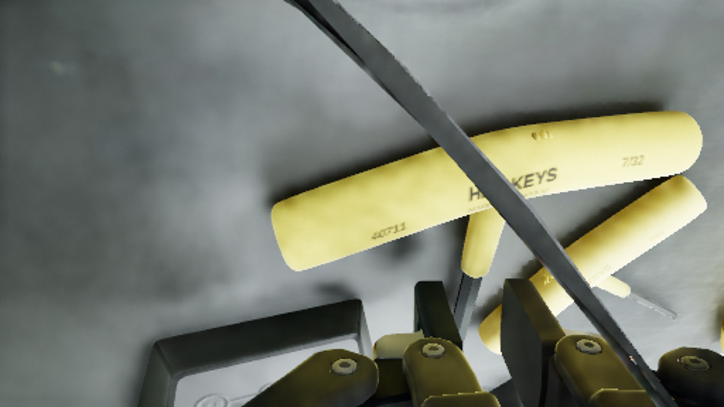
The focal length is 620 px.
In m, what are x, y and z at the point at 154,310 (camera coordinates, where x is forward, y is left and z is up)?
(0.151, 0.050, -0.026)

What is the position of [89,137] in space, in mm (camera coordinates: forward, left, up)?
(111, 48, 12)

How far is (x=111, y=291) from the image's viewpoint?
14.2 centimetres

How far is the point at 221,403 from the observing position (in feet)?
0.540

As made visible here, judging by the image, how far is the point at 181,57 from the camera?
0.345 ft

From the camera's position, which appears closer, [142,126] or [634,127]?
[142,126]

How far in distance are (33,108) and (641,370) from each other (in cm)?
9.7

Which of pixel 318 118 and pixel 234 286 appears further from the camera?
pixel 234 286

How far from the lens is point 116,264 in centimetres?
13.6

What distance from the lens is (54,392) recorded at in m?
0.162

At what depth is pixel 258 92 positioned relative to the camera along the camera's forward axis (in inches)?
4.54

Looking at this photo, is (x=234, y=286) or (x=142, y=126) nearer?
(x=142, y=126)

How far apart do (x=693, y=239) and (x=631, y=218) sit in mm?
56

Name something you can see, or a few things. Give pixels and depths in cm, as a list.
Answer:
- small yellow hex key (641, 222): 17.8 cm

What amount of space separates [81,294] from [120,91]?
0.056 meters

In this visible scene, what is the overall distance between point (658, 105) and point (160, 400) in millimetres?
148

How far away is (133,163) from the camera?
118 millimetres

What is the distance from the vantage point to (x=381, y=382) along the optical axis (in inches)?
4.82
